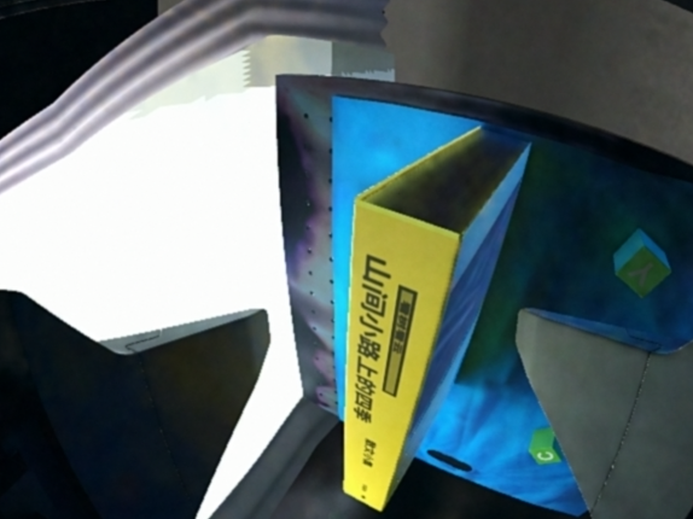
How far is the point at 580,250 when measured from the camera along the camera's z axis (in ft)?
0.77

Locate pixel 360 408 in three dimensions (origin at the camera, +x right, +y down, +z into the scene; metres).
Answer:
(0.006, 0.079, 0.184)

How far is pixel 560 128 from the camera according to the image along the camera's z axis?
20.7 centimetres

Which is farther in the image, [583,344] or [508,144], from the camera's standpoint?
[508,144]

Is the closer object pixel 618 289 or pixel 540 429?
pixel 618 289

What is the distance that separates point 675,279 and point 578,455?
240 mm

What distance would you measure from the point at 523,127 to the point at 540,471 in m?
0.41

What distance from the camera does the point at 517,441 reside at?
364mm

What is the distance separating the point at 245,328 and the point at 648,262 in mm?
240

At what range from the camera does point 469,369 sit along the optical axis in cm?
35.4

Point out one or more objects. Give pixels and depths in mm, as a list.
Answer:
- green cube (646, 266): 182 mm
- yellow box (461, 214): 120 mm

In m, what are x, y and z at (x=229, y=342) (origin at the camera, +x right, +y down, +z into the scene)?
(-0.026, 0.018, 0.077)

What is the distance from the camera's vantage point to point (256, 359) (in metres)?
0.09

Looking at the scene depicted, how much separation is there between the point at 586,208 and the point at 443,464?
426mm

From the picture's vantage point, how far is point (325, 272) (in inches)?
16.10

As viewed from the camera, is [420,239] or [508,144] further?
[508,144]

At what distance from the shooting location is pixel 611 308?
0.775 feet

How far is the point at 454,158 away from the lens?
171 millimetres
